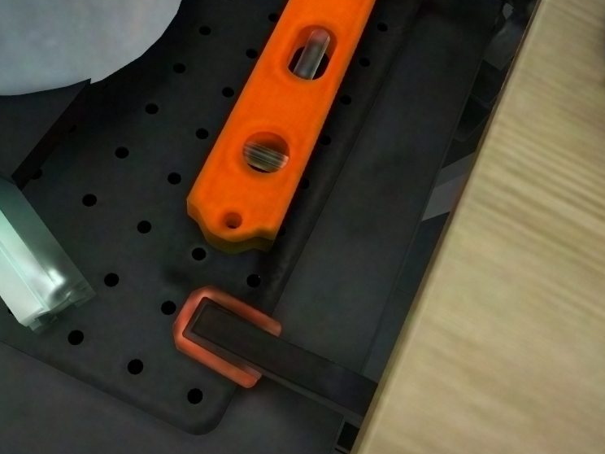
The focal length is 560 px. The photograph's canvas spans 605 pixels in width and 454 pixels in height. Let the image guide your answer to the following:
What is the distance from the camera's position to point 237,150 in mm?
231

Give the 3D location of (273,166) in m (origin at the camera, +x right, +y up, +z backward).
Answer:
(-0.012, 0.026, -0.236)

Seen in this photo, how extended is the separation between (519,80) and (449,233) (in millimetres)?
67

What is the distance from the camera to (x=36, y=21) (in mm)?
184

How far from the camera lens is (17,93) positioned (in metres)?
0.204

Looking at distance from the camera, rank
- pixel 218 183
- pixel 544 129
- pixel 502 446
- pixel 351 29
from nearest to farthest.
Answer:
1. pixel 502 446
2. pixel 544 129
3. pixel 218 183
4. pixel 351 29

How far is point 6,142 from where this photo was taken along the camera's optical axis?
7.79 inches

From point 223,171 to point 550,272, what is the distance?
12.7 centimetres

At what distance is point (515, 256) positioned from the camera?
0.560 ft

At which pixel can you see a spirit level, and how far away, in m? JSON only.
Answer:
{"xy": [276, 145], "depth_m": 0.245}

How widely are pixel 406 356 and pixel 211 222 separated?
3.89 inches

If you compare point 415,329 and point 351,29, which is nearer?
point 415,329

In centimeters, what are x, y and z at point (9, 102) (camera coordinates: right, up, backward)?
(-10.7, 4.5, -20.3)

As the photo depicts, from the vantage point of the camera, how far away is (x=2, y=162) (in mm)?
195

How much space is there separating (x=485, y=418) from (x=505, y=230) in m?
0.057

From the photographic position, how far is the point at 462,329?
0.160 metres

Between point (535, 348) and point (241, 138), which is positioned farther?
point (241, 138)

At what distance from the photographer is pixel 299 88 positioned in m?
0.247
